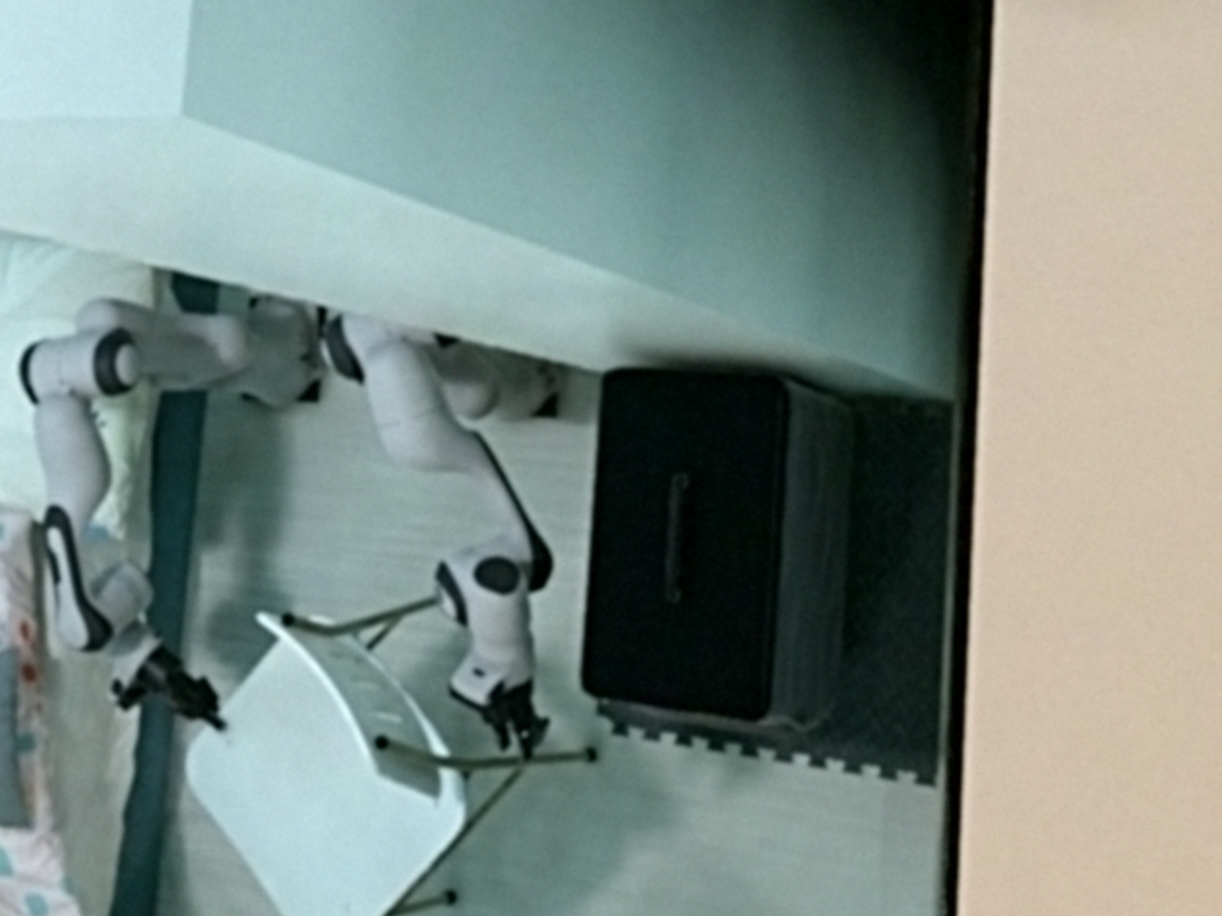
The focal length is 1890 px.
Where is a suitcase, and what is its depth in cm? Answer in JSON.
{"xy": [686, 597], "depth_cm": 252.8}
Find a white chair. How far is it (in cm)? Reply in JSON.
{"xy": [314, 769], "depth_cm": 311.3}
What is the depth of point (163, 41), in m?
1.142
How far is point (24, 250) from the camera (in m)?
3.439
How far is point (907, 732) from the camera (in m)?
3.058
